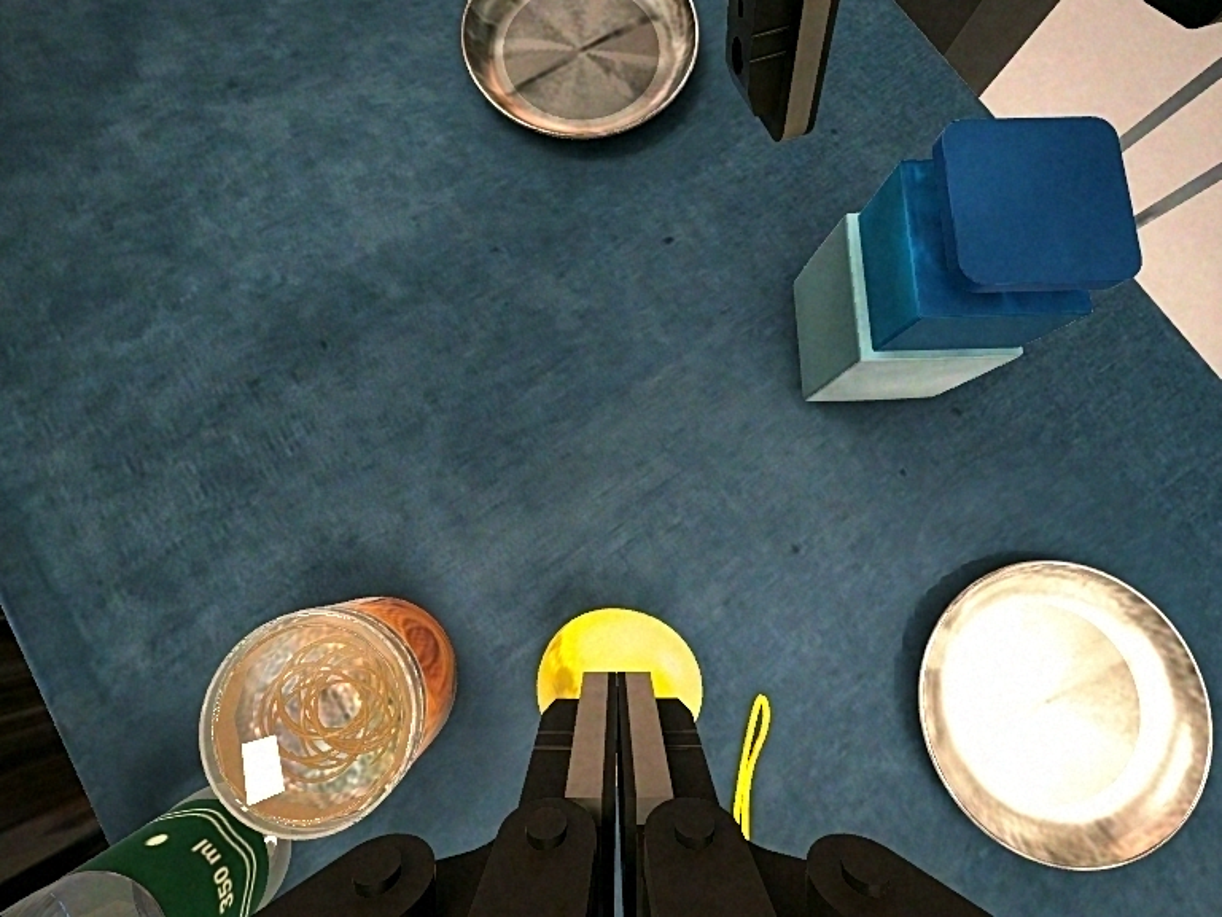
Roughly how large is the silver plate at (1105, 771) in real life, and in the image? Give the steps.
True size ~ 13.8 cm
Opposite edges: (966, 814), (1165, 616)
Size in pixels = sqrt((1165 - 966)**2 + (814 - 616)**2) = 281 px
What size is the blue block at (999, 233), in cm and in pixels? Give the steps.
True size ~ 8.7 cm
Opposite edges: (987, 117), (1011, 348)
Size in pixels = sqrt((1011 - 987)**2 + (348 - 117)**2) = 232 px
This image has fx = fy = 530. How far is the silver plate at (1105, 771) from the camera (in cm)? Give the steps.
Depth = focal length * true size / size in pixels = 530 * 13.8 / 281 = 26.0 cm
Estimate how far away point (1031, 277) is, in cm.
16.8
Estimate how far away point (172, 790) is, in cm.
25.4
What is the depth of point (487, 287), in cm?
29.6
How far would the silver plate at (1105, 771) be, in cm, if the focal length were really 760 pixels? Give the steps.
Depth = focal length * true size / size in pixels = 760 * 13.8 / 281 = 37.3 cm
